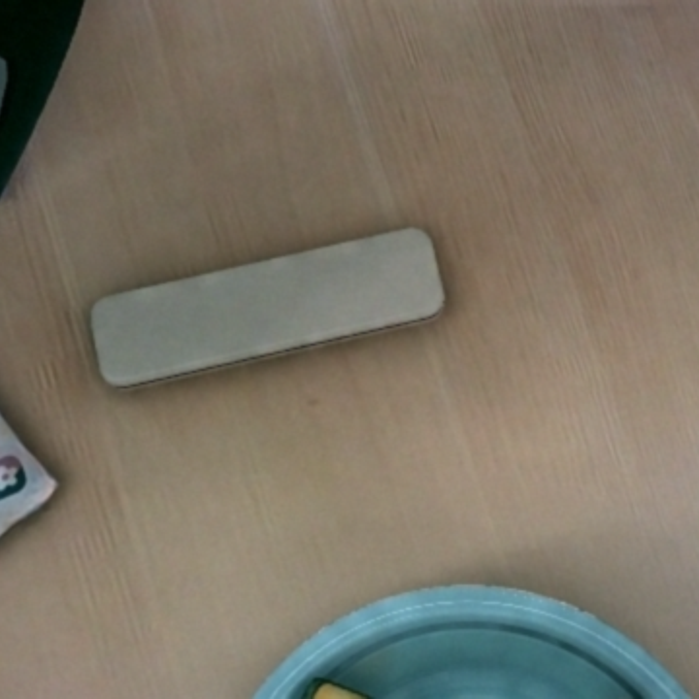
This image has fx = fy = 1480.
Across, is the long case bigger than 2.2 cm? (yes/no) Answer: Yes.
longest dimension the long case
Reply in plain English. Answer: The longest measurement of the long case is around 17.1 cm.
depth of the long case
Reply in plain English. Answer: Relative to the camera, the long case sits at a depth of 72.0 cm.
